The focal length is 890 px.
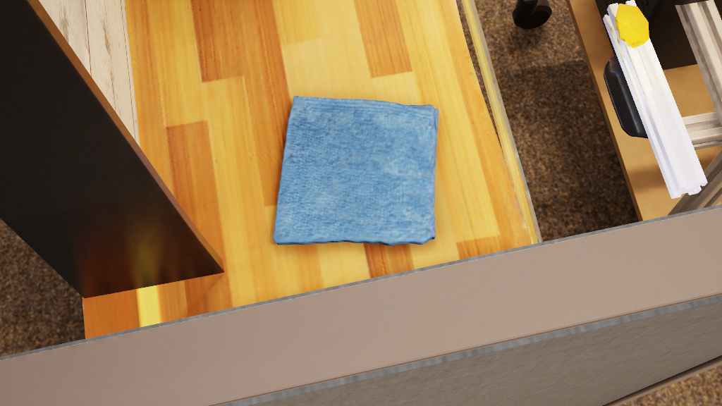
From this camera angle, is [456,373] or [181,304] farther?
[181,304]

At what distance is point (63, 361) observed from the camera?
1.013 feet

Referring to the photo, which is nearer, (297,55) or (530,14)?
(297,55)

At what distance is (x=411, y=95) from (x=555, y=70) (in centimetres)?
66.6

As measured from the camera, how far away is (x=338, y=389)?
320 millimetres

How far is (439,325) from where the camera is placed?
0.313m

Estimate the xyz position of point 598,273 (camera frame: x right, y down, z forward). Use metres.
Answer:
(0.085, 0.025, 0.319)

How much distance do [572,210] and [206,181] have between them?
67.5 centimetres

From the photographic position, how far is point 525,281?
318 mm

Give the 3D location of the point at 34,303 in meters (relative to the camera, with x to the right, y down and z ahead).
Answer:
(-0.410, 0.126, 1.122)

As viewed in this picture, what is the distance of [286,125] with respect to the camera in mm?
620

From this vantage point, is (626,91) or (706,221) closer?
(706,221)

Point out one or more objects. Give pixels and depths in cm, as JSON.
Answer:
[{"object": "folded blue cloth", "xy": [359, 174], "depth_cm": 59.9}]

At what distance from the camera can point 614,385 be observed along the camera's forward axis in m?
0.613

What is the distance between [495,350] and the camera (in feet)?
1.031

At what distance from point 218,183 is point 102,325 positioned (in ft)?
0.392

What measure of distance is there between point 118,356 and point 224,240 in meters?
0.281

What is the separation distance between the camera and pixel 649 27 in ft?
3.089
